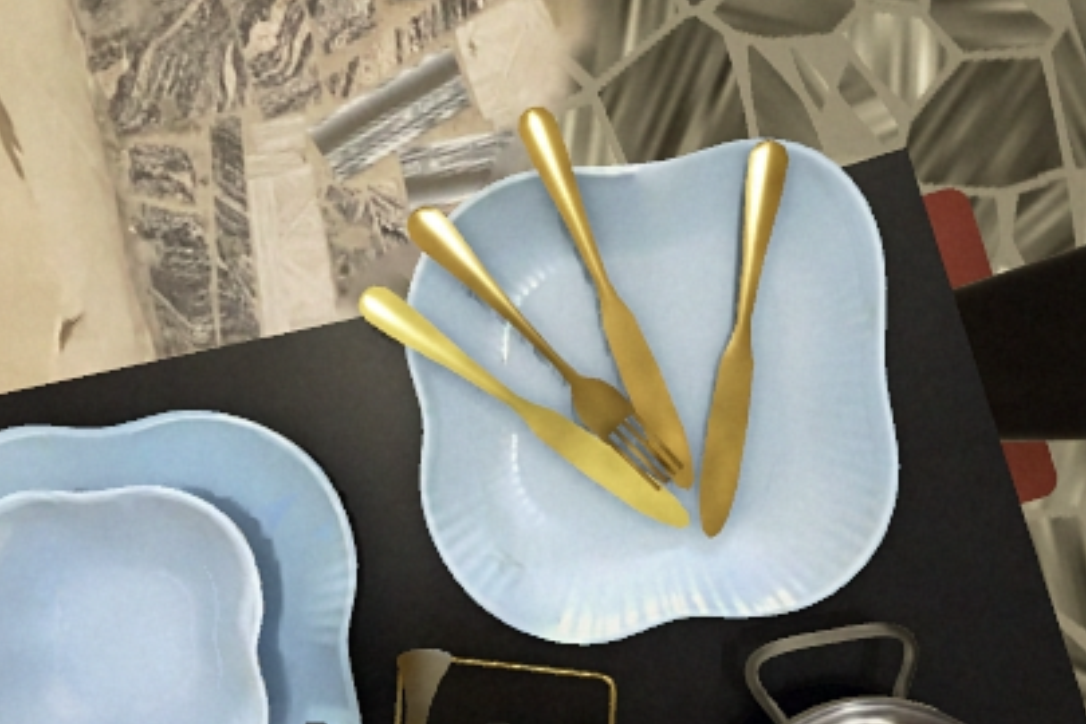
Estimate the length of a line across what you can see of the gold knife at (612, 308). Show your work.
Physical span ≈ 22.0 cm
Opposite edges: (529, 107), (688, 490)
Span in pixels = √((688 - 529)² + (490 - 107)²) = 415 px
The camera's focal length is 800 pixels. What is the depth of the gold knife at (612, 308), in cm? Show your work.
Depth = focal length · physical span / span in pixels = 800 · 22.0 / 415 = 42.4 cm
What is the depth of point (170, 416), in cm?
41.9
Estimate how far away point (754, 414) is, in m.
0.44
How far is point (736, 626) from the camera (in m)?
0.44
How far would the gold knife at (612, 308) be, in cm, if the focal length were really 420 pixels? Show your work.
Depth = focal length · physical span / span in pixels = 420 · 22.0 / 415 = 22.3 cm
